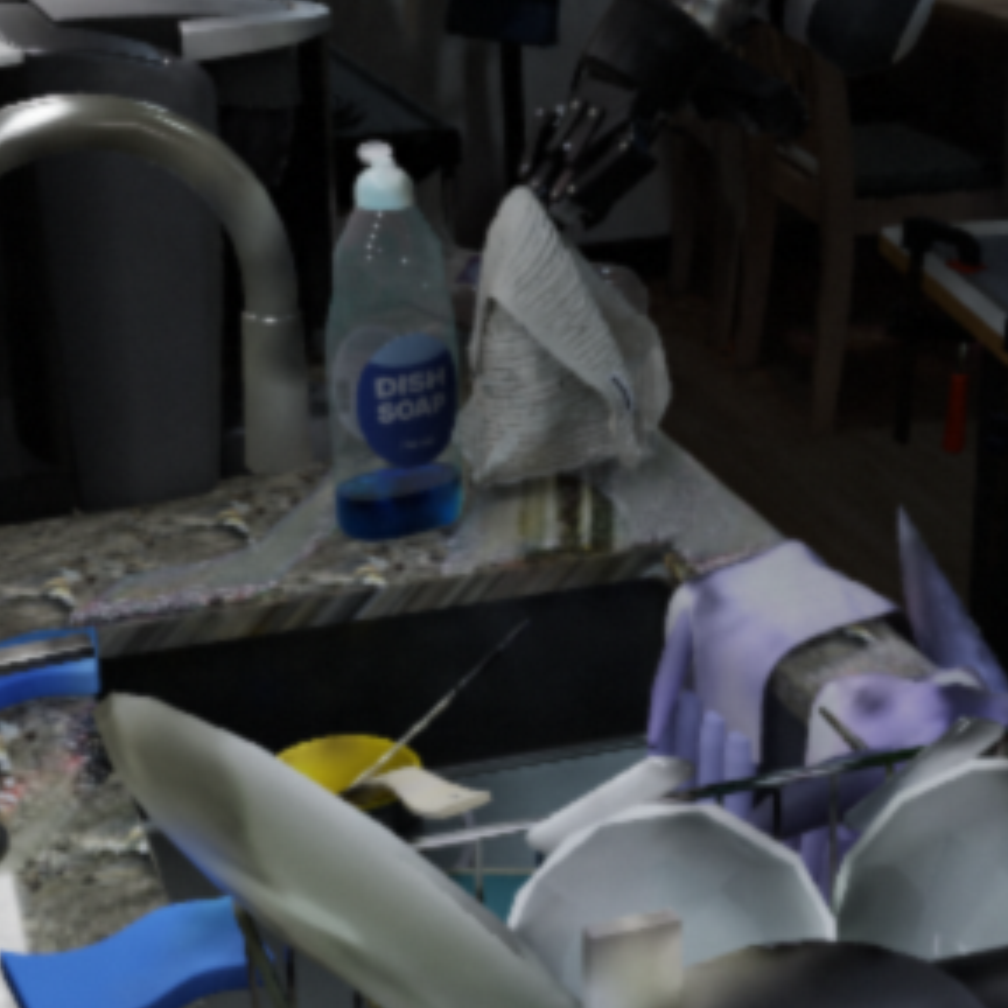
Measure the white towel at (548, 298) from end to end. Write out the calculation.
Physical span ≈ 18.7 cm
Endpoints: (535, 196), (572, 468)
Span in the image = √((572 - 535)² + (468 - 196)²) = 275 px
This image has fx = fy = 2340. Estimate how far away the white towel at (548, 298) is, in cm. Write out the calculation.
Distance = focal length × physical span / span in the image = 2340 × 18.7 / 275 = 159.1 cm
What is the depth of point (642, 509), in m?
1.523
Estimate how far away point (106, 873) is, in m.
1.090
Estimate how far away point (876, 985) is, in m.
0.656
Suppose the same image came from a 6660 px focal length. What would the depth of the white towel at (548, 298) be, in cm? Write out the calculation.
Distance = focal length × physical span / span in the image = 6660 × 18.7 / 275 = 452.9 cm
